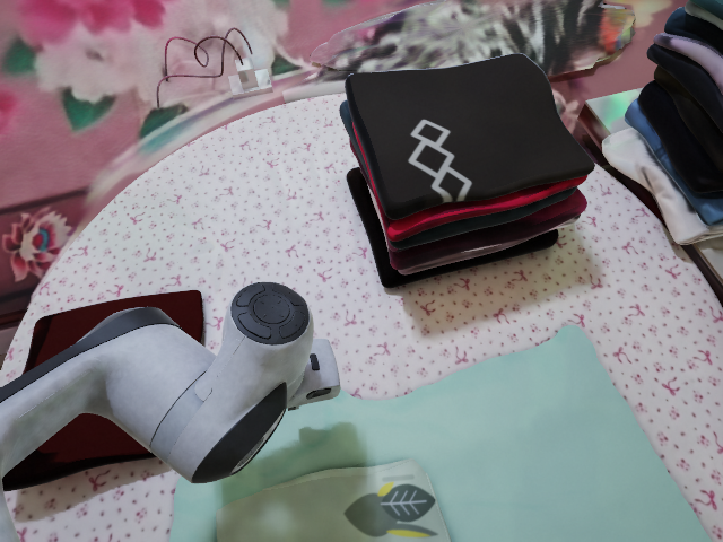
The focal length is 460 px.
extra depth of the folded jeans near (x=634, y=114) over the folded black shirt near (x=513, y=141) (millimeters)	211
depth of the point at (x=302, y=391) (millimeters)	513
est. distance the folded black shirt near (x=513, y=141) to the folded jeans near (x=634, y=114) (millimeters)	386
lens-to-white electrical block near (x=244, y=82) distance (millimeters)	1143
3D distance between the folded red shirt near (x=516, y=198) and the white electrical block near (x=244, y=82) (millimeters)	788
